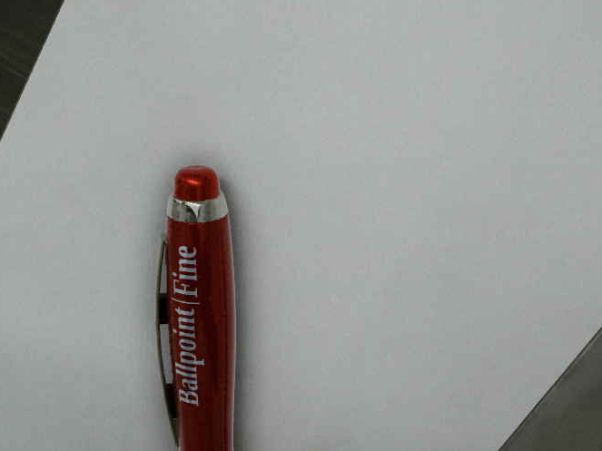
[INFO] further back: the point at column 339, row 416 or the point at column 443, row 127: The point at column 339, row 416.
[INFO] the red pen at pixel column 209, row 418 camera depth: 0.14 metres.
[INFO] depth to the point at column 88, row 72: 0.13 metres.
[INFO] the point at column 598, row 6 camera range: 0.13 metres.
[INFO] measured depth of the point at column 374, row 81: 0.13 metres.
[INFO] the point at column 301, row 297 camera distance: 0.15 metres.
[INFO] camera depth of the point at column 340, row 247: 0.15 metres.
